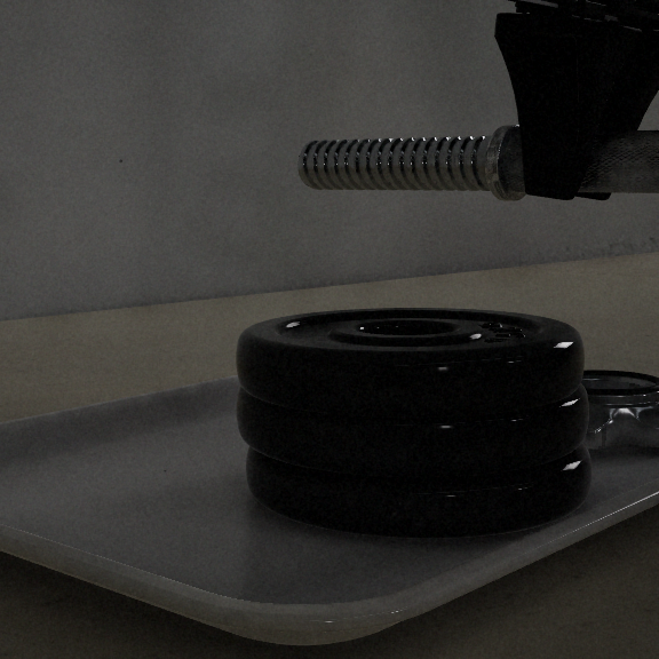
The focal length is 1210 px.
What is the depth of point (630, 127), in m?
0.508
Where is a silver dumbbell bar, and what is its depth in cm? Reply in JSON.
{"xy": [462, 155], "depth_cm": 53.6}
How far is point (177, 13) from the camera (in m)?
0.836
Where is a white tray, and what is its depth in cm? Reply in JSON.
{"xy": [223, 554], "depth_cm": 28.5}
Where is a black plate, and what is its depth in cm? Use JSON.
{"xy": [262, 433], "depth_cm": 31.1}
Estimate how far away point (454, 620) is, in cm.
25.2
